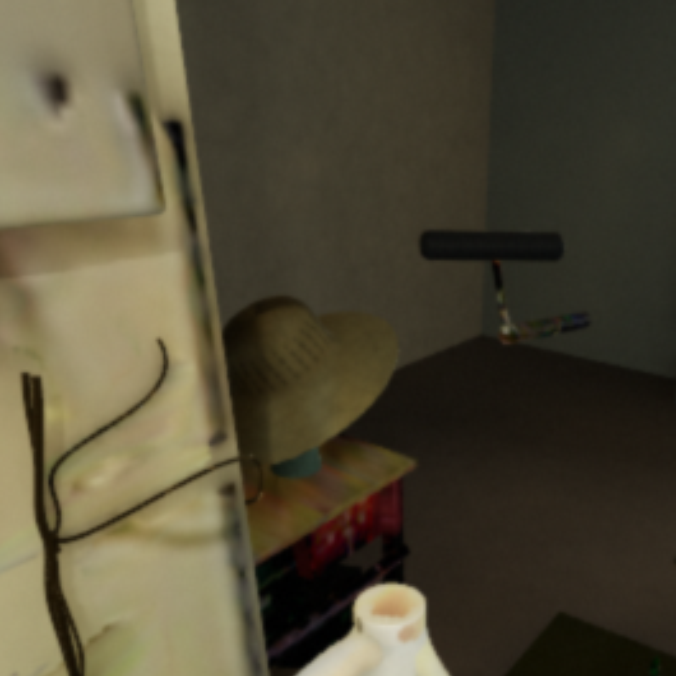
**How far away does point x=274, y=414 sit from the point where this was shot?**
46.0 inches

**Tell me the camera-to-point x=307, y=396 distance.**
46.1 inches

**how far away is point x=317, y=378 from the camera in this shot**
46.7 inches

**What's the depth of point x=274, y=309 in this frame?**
47.4 inches

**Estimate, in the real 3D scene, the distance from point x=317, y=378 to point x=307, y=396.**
1.4 inches

